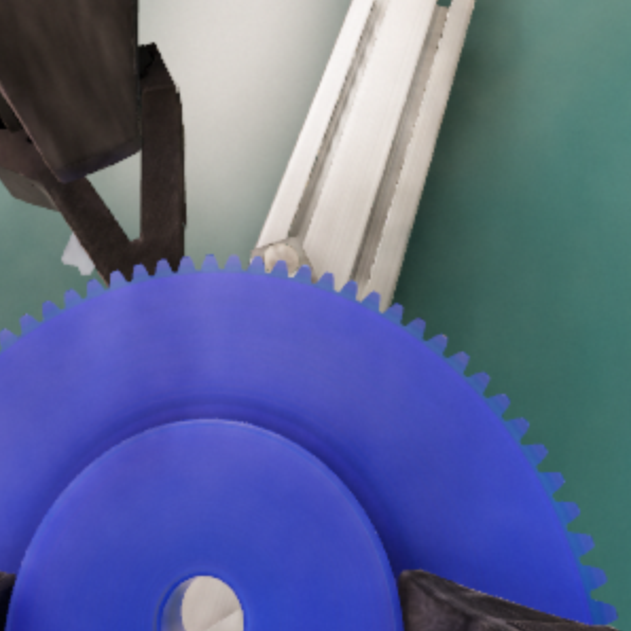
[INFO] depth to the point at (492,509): 4.3 inches.
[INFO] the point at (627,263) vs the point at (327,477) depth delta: 8.2 inches.
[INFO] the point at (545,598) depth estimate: 4.2 inches.
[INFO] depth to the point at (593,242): 12.2 inches.
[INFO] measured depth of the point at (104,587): 3.6 inches.
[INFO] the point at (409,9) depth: 12.0 inches.
